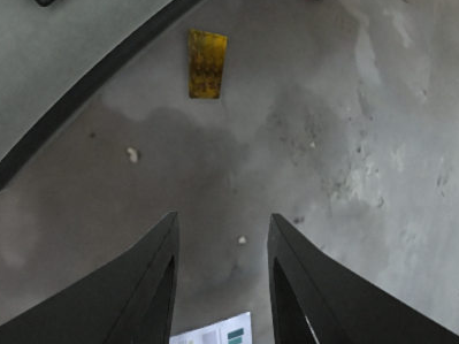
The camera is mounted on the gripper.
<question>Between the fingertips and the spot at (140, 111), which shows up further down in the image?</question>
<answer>The fingertips</answer>
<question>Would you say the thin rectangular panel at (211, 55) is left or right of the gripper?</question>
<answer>Left</answer>
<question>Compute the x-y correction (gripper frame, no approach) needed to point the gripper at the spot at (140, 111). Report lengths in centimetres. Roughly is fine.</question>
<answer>Left 9 centimetres and down 7 centimetres</answer>
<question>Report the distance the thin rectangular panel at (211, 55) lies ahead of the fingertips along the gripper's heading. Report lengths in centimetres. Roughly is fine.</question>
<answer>33 centimetres</answer>
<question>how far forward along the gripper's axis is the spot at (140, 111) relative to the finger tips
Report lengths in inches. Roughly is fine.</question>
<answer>11 inches</answer>
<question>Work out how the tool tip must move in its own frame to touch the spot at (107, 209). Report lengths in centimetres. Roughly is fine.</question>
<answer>Left 13 centimetres, down 16 centimetres and forward 20 centimetres</answer>
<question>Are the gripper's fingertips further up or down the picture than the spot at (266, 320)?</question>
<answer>Up</answer>
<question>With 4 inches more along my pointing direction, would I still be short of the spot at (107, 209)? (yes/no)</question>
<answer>Yes</answer>
